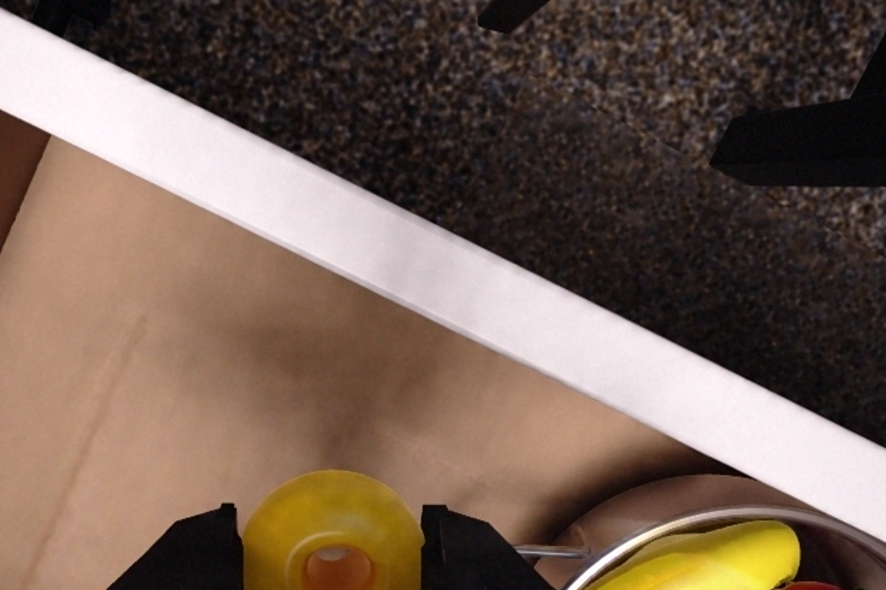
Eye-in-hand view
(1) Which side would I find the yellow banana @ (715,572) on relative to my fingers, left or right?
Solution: Right.
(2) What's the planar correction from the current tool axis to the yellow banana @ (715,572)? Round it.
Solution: 8 centimeters to the right, then 2 centimeters down.
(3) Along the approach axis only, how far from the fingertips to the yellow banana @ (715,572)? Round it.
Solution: 5 centimeters.
